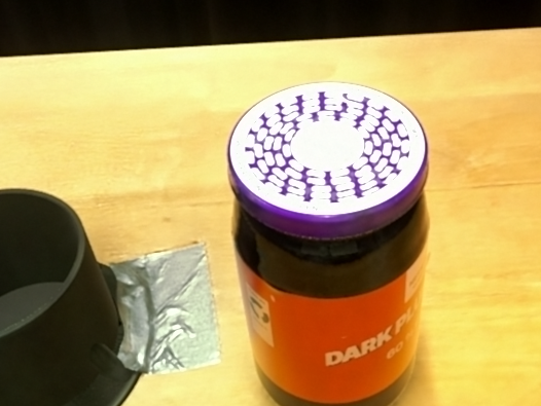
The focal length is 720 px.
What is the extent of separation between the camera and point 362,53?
0.48m

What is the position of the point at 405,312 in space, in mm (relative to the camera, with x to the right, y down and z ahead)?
(49, 39, 259)

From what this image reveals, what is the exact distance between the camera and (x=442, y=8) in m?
0.77

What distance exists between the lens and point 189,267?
370 mm

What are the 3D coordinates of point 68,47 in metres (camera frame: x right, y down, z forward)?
(-0.212, -0.166, 0.775)

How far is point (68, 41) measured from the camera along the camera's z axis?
0.77 meters

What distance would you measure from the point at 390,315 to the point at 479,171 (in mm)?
177

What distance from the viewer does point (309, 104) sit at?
248mm

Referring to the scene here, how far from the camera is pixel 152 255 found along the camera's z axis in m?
0.38

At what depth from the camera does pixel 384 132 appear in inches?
9.29

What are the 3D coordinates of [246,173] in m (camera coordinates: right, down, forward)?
(-0.007, -0.010, 0.226)

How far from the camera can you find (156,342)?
34.1 centimetres

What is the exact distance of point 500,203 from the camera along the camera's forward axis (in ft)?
1.25
